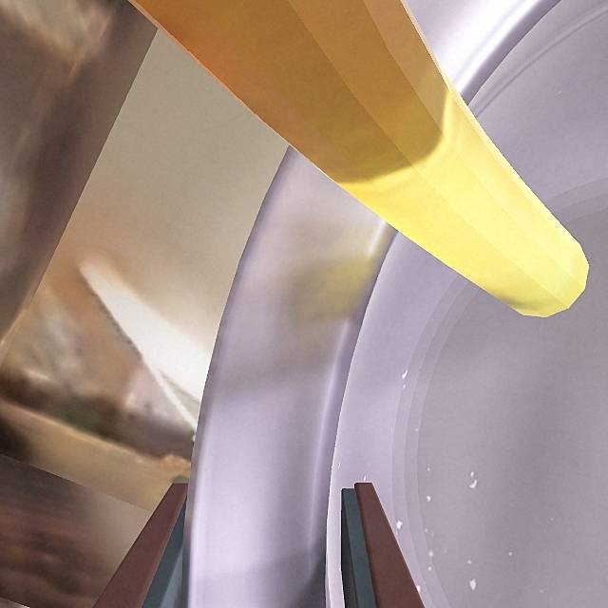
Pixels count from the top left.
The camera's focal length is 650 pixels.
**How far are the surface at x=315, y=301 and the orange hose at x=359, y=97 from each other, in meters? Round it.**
Approximately 0.07 m

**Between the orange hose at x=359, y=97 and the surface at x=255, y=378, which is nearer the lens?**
The orange hose at x=359, y=97

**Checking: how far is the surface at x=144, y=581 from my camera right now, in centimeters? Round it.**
Approximately 11 cm

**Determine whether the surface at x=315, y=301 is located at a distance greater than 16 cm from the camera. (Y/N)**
N

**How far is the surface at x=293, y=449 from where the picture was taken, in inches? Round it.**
Approximately 5 in

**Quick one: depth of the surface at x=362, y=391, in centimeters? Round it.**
Approximately 24 cm

